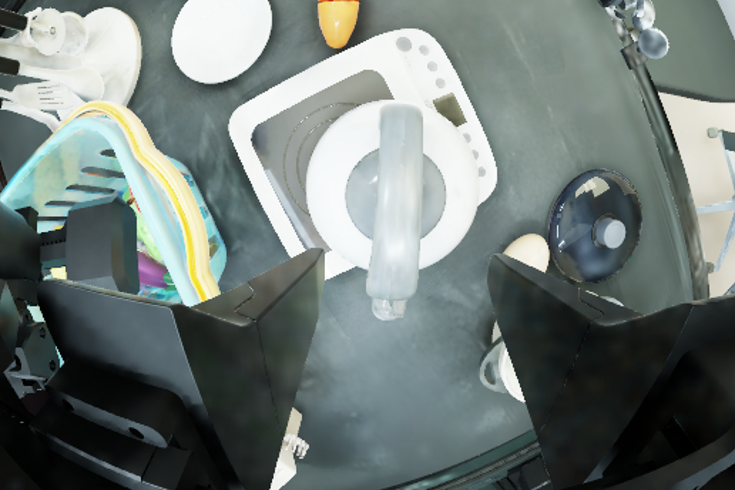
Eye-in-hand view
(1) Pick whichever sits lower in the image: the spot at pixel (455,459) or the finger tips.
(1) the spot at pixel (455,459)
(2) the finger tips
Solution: 1
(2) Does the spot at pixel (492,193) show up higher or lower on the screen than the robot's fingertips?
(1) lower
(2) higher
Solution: 2
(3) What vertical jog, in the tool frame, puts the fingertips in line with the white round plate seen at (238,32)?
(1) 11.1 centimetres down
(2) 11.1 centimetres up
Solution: 2
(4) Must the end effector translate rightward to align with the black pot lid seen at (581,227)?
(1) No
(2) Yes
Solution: 2
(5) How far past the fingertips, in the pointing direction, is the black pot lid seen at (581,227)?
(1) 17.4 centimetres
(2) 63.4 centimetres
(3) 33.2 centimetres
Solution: 1
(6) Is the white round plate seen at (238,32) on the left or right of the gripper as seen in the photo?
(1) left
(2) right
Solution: 1
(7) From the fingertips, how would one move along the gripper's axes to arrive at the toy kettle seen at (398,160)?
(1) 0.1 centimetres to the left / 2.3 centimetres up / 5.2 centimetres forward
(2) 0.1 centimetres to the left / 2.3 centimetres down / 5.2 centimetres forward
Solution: 1
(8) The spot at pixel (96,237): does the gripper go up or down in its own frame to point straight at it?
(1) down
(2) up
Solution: 1
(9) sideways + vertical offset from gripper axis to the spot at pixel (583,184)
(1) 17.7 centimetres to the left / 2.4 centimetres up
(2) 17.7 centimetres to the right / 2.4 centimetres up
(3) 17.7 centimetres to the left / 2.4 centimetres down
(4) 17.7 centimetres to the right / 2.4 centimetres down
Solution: 4
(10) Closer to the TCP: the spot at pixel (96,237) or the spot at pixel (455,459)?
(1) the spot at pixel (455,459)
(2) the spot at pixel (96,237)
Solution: 2
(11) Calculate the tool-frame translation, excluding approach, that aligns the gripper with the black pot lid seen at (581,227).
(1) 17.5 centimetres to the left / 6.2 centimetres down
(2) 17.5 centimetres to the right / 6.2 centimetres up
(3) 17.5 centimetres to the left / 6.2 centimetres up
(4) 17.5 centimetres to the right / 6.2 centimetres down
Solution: 4
